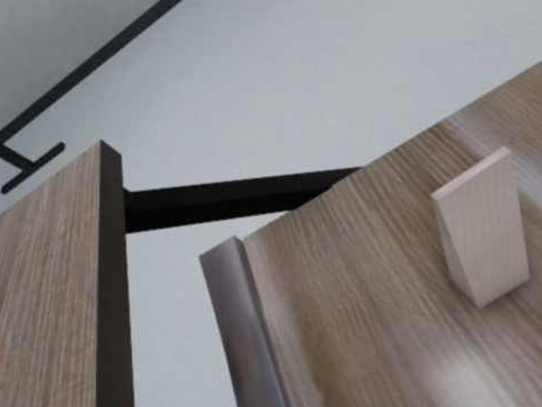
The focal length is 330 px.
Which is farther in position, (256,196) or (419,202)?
(256,196)

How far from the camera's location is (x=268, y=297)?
23.0 centimetres

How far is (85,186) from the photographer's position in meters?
0.150

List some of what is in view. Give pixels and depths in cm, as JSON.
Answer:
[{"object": "natural wood wedge block", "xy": [479, 223], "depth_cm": 12.9}]

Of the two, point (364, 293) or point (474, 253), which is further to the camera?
point (364, 293)

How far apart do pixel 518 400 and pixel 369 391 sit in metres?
0.065

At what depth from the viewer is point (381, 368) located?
0.177 m

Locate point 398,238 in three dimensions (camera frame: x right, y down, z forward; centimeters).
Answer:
(7.9, 2.2, 20.8)

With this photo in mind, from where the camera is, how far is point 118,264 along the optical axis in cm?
12.6

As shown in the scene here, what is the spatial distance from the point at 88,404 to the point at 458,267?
5.89 inches

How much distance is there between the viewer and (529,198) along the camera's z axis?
0.609ft

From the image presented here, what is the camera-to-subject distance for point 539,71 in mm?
221

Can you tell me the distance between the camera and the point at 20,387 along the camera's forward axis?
0.103 m

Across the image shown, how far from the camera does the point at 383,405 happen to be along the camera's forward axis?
0.168 m

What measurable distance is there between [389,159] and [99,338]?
209mm

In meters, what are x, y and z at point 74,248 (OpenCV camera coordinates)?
(-0.076, 0.018, 0.129)

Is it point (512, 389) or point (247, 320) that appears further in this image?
point (247, 320)
